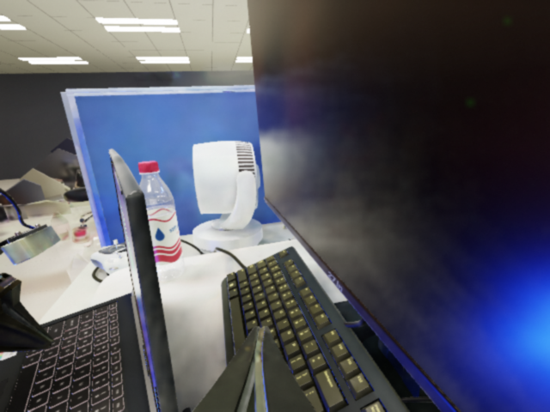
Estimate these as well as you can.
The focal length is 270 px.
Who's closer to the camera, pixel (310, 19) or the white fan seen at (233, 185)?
Pixel (310, 19), by the look of it.

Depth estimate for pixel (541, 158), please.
About 7.8 cm.

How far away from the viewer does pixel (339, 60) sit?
I'd estimate 18.0 cm.

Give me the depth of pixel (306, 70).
23.7 cm, roughly.

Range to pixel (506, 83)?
The depth is 8.5 cm.

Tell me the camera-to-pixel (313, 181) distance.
The depth is 25.9 cm.

